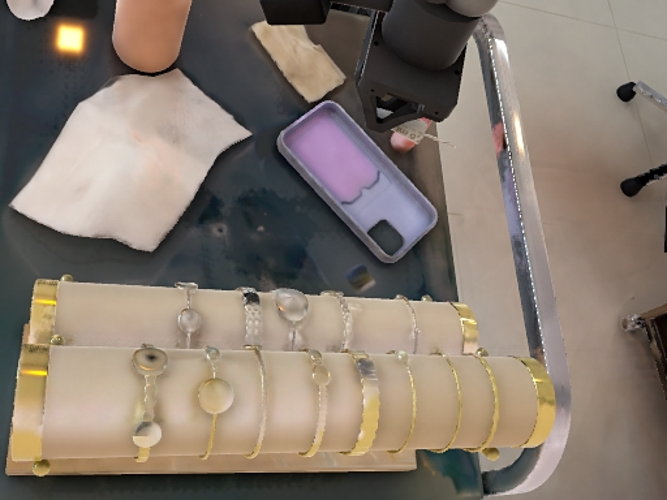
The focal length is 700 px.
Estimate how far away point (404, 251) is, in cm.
61.8
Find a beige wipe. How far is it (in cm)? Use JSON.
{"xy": [309, 70], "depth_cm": 66.0}
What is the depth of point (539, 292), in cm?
53.9
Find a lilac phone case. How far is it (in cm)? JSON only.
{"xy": [343, 184], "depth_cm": 63.3}
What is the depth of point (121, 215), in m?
0.521
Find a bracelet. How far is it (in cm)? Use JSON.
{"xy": [146, 363], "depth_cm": 33.1}
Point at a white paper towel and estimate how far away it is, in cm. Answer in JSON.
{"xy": [127, 132], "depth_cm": 56.3}
